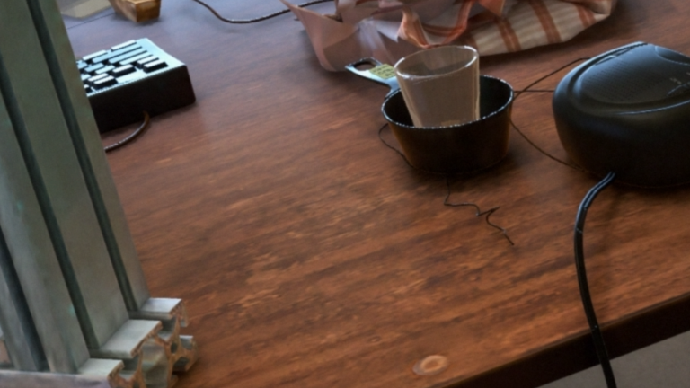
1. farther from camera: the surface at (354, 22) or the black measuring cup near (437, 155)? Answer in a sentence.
The surface at (354, 22) is the more distant one.
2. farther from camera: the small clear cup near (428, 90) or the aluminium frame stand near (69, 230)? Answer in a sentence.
The small clear cup is the more distant one.
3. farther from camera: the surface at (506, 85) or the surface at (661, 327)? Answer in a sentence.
The surface at (506, 85) is the more distant one.
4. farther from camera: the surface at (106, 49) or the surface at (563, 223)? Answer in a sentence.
The surface at (106, 49) is the more distant one.
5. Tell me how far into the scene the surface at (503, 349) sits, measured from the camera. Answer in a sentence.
It's roughly 40.8 inches from the lens.
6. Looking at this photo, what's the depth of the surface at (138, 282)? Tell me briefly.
42.7 inches from the camera.
